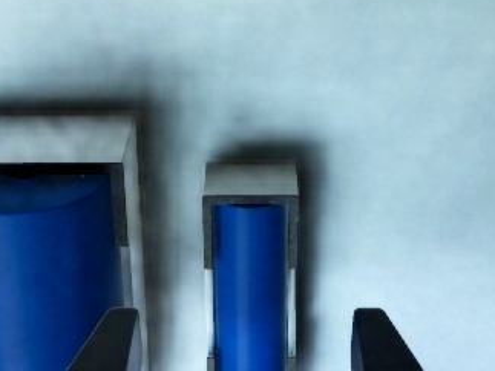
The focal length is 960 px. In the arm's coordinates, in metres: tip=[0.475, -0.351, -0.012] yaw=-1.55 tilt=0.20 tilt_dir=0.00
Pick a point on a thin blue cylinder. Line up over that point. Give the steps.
Thin blue cylinder: pixel (238, 316)
Where the gripper would land: (248, 144)
Error right in the image ≈ -0.003 m
Error up in the image ≈ -0.032 m
Image right, in the arm's axes = (cos(yaw), sin(yaw)) = (cos(-1.55), sin(-1.55)) = (0.021, -1.000)
Image up, in the arm's axes = (-sin(yaw), cos(yaw)) = (1.000, 0.021)
Move = error right * image right + error up * image up = -0.003 * (0.021, -1.000) + (-0.032) * (1.000, 0.021) = (-0.032, 0.002) m
Goal = tip + move = (0.475, -0.351) + (-0.032, 0.002) = (0.443, -0.349) m
Distance to move = sqrt((-0.032)^2 + 0.002^2) = 0.032 m
Lined up to begin with (within 0.02 m)? 0.032 >= 0.02, so no
